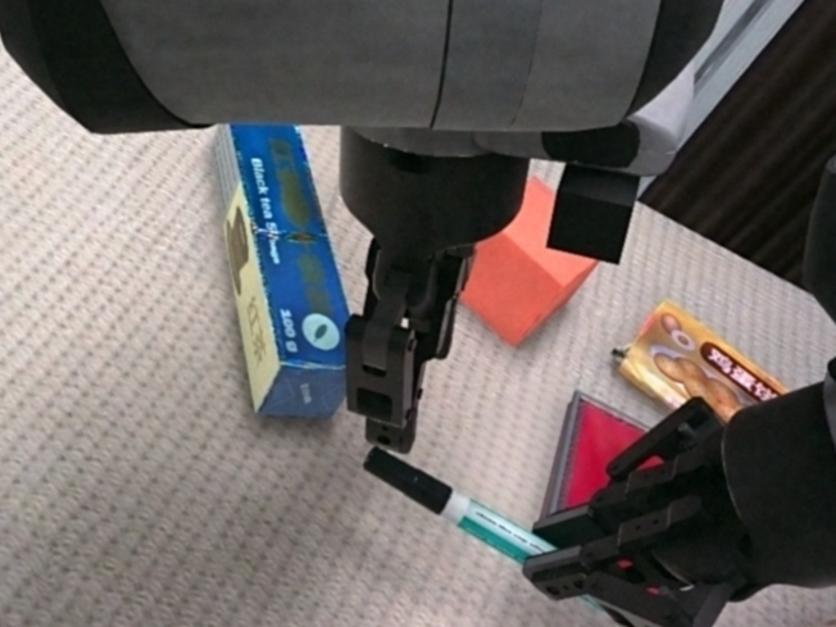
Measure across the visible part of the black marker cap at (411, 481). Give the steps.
Actual span ≈ 4.5 cm
Opposite edges: (367, 455), (447, 502)
Span in pixels = √((447 - 367)² + (502 - 455)²) = 93 px
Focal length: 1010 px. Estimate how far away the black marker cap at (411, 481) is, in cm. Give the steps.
Distance from the camera = focal length · actual span / span in pixels = 1010 · 4.5 / 93 = 48.9 cm
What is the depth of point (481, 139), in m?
0.341
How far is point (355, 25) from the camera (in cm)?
21.8
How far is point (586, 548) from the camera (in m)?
0.463
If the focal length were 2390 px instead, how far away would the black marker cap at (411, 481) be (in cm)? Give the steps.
Distance from the camera = focal length · actual span / span in pixels = 2390 · 4.5 / 93 = 115.6 cm
